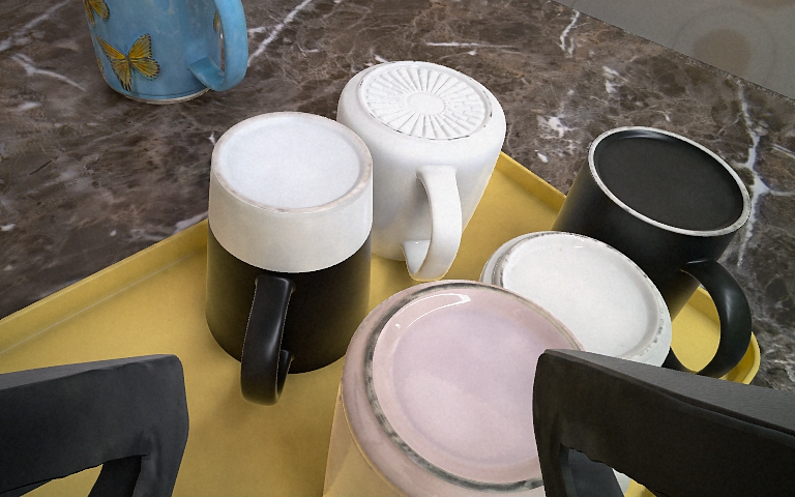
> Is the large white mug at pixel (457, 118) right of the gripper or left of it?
I'm going with right.
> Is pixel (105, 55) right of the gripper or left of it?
I'm going with left.
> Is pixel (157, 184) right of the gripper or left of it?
I'm going with left.
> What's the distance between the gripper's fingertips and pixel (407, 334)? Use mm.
I'd put it at 104 mm.
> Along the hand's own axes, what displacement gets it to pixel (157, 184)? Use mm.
Using the gripper's own axes, the move from the fingertips to pixel (157, 184) is 146 mm to the left, 26 mm down and 302 mm forward.
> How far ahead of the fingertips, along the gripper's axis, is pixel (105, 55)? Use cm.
About 35.5 cm, forward only.
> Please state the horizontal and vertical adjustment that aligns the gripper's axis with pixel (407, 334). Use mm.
The gripper should go 9 mm to the right and 35 mm down.
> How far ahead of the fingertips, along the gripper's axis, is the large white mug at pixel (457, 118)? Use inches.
About 10.0 in.
